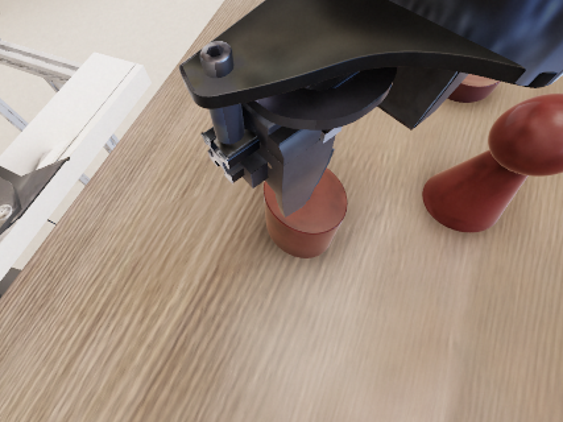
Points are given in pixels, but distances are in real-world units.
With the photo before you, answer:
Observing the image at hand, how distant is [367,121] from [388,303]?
11.7cm

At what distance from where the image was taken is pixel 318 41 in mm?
50

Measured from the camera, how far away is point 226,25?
25.2 centimetres

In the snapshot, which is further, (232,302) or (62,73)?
(62,73)

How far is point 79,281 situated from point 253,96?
0.560 feet

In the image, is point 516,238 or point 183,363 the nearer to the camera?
point 183,363

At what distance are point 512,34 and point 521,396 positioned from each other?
0.160 m

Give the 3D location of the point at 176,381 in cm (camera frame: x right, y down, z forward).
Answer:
(-5.3, 8.5, 14.0)

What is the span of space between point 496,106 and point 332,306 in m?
0.169

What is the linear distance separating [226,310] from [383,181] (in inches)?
4.69

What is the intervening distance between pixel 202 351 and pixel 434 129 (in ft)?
0.631

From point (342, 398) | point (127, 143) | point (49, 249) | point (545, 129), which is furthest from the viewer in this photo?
point (127, 143)

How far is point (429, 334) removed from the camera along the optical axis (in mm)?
156

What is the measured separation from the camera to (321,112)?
5.5 cm

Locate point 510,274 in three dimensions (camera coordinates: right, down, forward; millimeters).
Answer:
(110, 32, 169)

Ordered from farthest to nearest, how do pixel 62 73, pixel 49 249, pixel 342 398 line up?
1. pixel 62 73
2. pixel 49 249
3. pixel 342 398

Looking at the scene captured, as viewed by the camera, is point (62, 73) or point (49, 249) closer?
point (49, 249)

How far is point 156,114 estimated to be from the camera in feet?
0.691

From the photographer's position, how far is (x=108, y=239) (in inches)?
6.64

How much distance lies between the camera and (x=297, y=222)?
5.27 inches

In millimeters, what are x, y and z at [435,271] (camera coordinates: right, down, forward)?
(76, 31, 169)

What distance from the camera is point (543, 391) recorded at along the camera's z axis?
0.488 feet

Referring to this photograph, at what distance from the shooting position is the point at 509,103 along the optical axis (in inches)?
8.48
